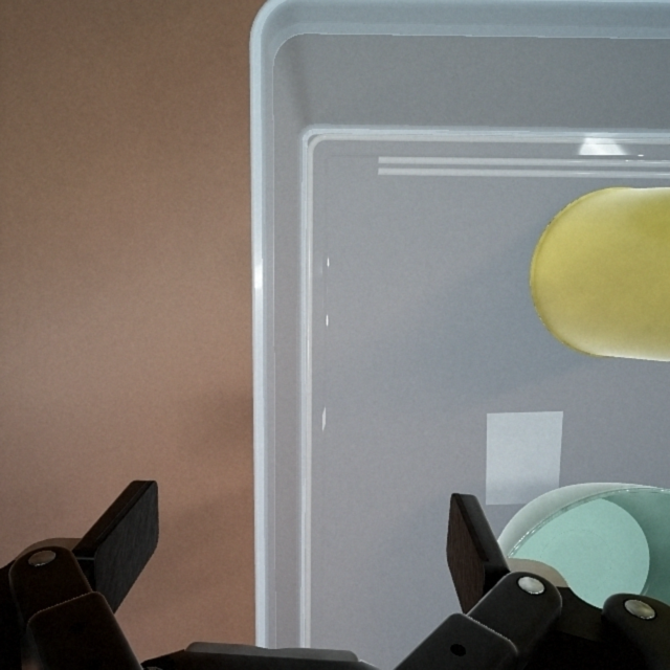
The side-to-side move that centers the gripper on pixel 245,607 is 39mm to the left.
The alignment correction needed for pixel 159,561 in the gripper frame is 82mm to the left and 78mm down.
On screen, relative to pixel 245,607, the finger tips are higher.
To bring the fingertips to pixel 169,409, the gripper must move 74mm to the left, 1mm up and 83mm forward.
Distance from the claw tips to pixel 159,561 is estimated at 138mm.
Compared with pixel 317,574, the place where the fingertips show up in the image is higher.
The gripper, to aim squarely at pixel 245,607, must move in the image down.
